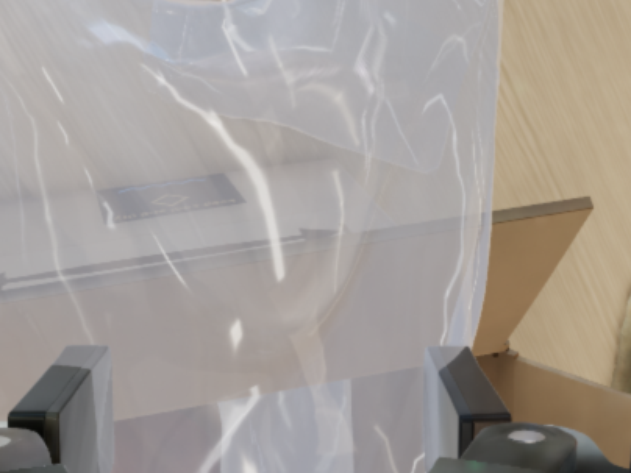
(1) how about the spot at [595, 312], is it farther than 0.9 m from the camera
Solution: no
